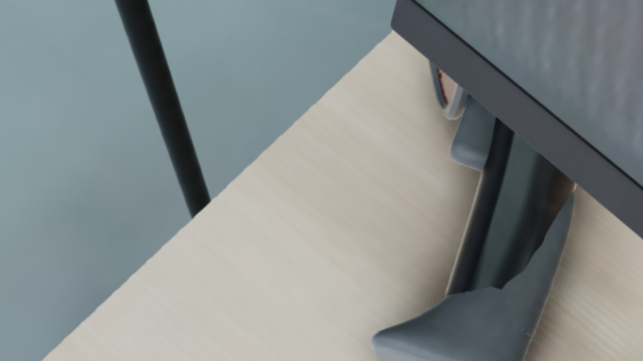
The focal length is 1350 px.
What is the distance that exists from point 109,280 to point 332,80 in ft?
1.234

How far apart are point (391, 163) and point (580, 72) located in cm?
16.2

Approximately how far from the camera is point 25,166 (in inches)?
65.69

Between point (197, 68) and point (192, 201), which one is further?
point (197, 68)

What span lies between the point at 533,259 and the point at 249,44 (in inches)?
51.95

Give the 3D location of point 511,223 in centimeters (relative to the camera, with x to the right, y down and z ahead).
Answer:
(6.2, 1.4, 43.9)

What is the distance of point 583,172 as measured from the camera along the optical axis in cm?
35.3

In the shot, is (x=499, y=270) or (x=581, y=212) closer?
(x=499, y=270)

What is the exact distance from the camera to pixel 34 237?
162.0cm

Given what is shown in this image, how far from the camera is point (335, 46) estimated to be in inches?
67.67

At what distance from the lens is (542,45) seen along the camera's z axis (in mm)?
341

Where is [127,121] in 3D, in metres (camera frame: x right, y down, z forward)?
(-0.243, -0.075, 1.689)

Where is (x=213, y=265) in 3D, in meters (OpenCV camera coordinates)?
(-0.038, 0.030, 0.477)

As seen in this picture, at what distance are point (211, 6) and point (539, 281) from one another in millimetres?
1371

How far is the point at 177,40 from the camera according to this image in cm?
174.1

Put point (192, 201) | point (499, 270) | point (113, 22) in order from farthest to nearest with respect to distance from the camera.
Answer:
1. point (113, 22)
2. point (192, 201)
3. point (499, 270)

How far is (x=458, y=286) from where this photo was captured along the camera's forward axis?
43.5 cm

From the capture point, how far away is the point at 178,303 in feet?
1.546

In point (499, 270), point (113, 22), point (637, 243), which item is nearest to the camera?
point (499, 270)

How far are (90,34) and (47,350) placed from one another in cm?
43.9

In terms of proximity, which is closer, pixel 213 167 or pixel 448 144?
pixel 448 144

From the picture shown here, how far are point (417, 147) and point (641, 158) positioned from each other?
0.544ft

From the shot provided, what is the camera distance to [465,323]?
42.7cm
